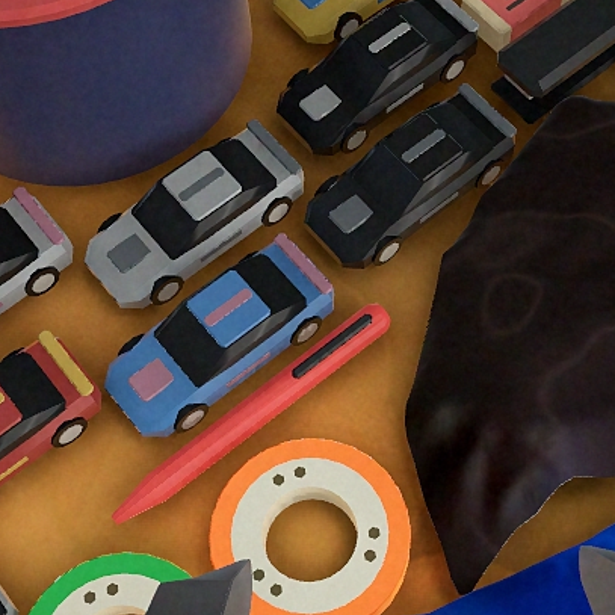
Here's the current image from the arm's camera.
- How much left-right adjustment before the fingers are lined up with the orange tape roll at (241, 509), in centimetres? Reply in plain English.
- Seen from the wrist camera, the orange tape roll at (241, 509) is offset from the fingertips by 4 centimetres to the left.
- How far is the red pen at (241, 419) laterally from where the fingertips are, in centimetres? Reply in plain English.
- Relative to the jaws, the side-to-side position of the red pen at (241, 419) is 4 centimetres to the left.
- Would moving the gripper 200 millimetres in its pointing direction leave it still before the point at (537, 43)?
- No.
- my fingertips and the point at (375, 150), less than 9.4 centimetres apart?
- No.
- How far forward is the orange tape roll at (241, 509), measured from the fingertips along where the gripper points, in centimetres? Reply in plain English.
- The gripper's remaining advance to be level with the orange tape roll at (241, 509) is 7 centimetres.
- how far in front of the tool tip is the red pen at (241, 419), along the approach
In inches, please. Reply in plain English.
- Projected onto the approach axis, the distance from the fingertips to the red pen at (241, 419) comes to 3 inches.
